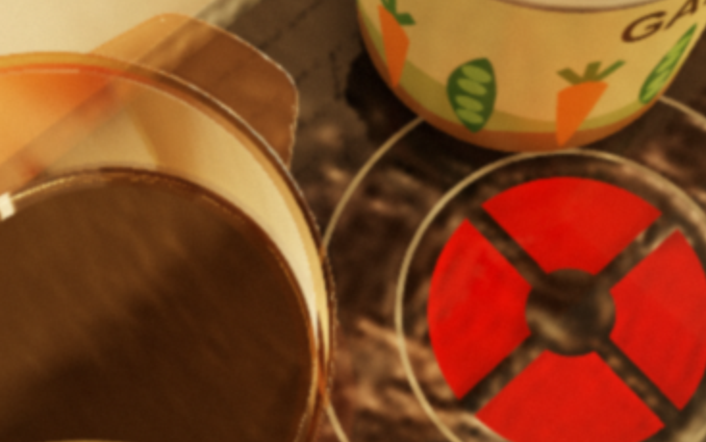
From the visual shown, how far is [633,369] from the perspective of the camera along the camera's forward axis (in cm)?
16.9

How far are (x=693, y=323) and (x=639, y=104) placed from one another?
1.58 inches

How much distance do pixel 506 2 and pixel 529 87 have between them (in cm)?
2.6

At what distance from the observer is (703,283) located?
0.568ft

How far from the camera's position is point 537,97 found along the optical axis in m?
0.158

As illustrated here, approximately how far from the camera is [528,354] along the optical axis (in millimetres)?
171

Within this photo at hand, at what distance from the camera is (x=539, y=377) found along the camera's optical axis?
0.170 meters

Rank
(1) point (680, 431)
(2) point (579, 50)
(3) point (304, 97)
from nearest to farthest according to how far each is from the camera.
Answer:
(2) point (579, 50) < (1) point (680, 431) < (3) point (304, 97)

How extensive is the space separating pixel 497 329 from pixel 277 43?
2.72 inches

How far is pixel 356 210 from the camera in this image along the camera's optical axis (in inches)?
7.11

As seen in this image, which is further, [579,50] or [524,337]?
[524,337]

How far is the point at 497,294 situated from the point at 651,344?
0.028 meters

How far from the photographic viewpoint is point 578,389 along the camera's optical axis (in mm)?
169

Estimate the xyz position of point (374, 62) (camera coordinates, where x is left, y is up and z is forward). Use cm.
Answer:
(-0.4, 3.0, 18.7)

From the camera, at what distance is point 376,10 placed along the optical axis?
0.540 feet

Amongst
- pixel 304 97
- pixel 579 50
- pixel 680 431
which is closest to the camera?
pixel 579 50

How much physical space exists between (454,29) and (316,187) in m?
0.048

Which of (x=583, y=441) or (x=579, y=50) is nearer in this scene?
(x=579, y=50)

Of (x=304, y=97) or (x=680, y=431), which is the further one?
(x=304, y=97)

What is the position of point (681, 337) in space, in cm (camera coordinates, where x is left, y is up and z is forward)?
(-5.8, -2.0, 17.0)

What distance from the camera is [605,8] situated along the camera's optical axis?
5.11 inches

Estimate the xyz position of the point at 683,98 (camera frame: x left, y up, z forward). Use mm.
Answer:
(-62, 23, 184)

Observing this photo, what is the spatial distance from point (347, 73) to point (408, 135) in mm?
17
